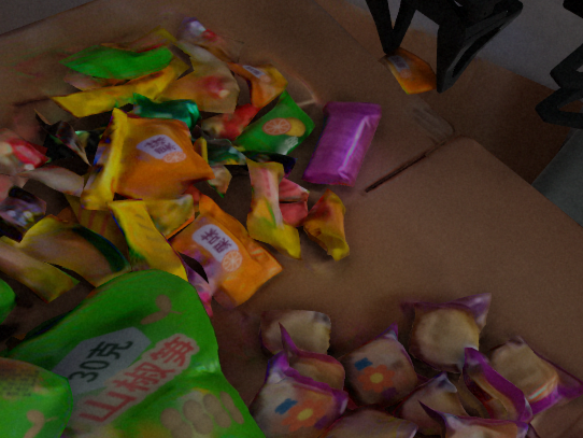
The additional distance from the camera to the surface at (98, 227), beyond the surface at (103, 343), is 8.0 cm.
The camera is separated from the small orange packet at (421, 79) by 61.2 cm.
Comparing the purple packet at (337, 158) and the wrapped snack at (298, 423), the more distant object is the purple packet.
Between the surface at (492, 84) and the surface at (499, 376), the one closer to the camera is the surface at (499, 376).
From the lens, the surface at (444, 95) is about 140.2 cm away.
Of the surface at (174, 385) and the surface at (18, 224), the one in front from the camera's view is the surface at (174, 385).
